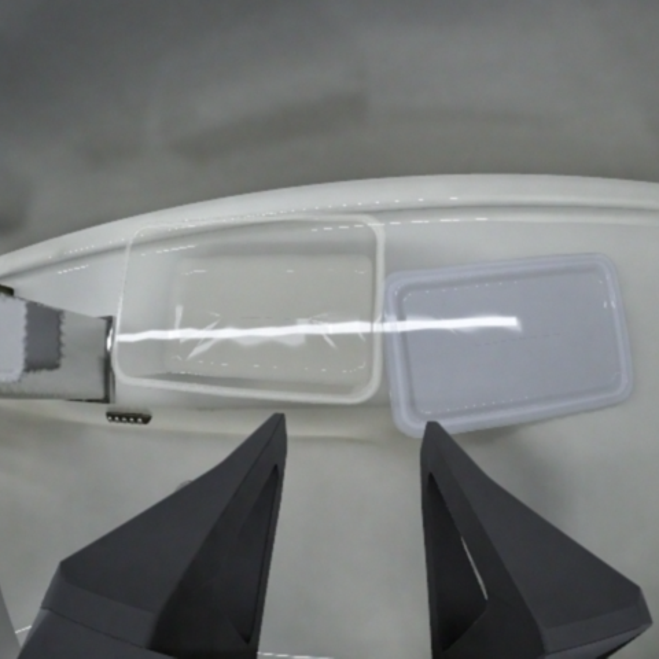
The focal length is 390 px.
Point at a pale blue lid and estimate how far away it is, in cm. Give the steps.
Pixel: (530, 379)
Opposite edges: (496, 260), (516, 424)
Size in pixels = √((516 − 496)² + (424 − 260)²) = 165 px
Physical size ≈ 8.3 cm
Depth = focal length × physical size / size in pixels = 390 × 8.3 / 165 = 19.6 cm
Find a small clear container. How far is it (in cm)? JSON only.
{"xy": [220, 276], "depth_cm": 21.3}
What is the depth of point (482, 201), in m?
0.198
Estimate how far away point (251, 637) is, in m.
0.071
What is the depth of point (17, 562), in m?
0.271
